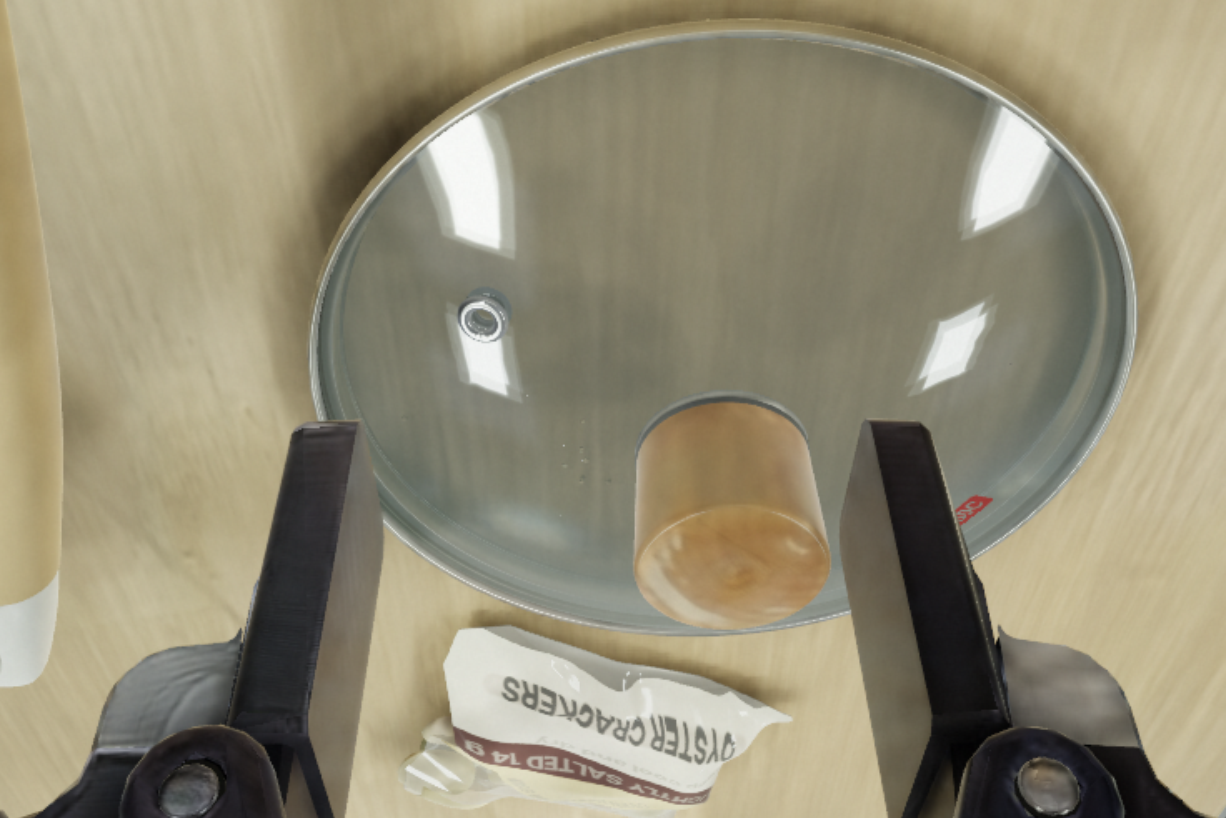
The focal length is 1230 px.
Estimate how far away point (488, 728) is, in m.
0.341
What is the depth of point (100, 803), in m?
0.102
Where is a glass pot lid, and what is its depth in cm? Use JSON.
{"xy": [717, 239], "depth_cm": 21.6}
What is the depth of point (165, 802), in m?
0.096
